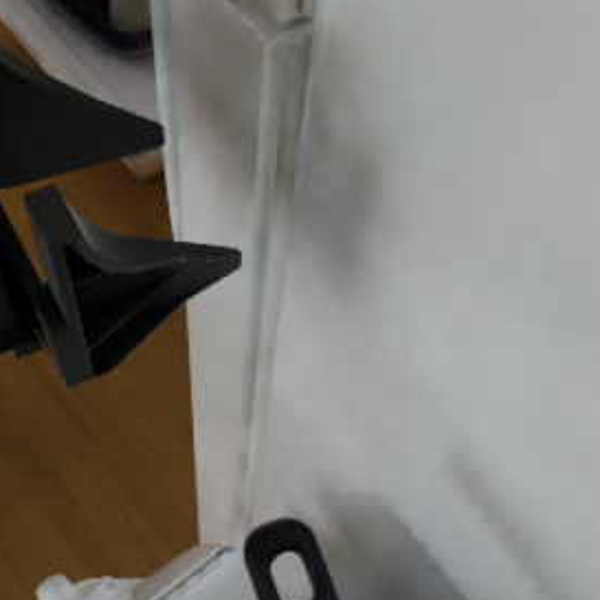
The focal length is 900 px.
what is distance between the surface at [157, 583] and the surface at [201, 91]
(in cm) Just the number.
Answer:
28
The surface at [409, 69] is how far from the camera? (in cm) Just the number.
Answer:
29
Of the surface at [515, 258] and the surface at [157, 583], which lies nearer to the camera?
Answer:
surface at [515, 258]
Camera distance of the surface at [495, 62]? (in cm) Just the number.
Answer:
25
Which object has the greater depth, the surface at [365, 157] or the surface at [201, 91]?
Answer:
surface at [201, 91]
Find the depth of the surface at [163, 519]. (in cm) Just the number.
Answer:
143
